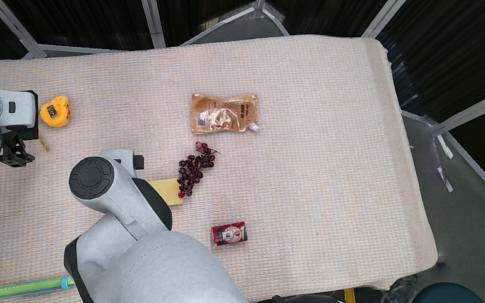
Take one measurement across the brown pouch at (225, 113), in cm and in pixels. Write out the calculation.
Physical size: about 18.4 cm
Edges: (190, 113), (257, 113)
Apparent size = 257 - 190 = 67 px
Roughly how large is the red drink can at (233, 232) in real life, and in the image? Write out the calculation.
Physical size: about 8.5 cm
Edges: (212, 237), (246, 230)
Apparent size = sqrt((246 - 212)^2 + (237 - 230)^2) = 35 px
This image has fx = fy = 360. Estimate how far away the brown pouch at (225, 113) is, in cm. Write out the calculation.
Distance from the camera = focal length * physical size / apparent size = 360 * 18.4 / 67 = 98.9 cm
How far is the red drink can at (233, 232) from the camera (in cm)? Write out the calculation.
Distance from the camera = focal length * physical size / apparent size = 360 * 8.5 / 35 = 87.4 cm
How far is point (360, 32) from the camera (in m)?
1.363
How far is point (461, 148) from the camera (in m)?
1.738
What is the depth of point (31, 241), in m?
0.879
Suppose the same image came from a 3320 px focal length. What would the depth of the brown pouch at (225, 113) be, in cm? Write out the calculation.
Distance from the camera = focal length * physical size / apparent size = 3320 * 18.4 / 67 = 911.8 cm
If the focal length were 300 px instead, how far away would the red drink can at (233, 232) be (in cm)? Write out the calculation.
Distance from the camera = focal length * physical size / apparent size = 300 * 8.5 / 35 = 72.9 cm
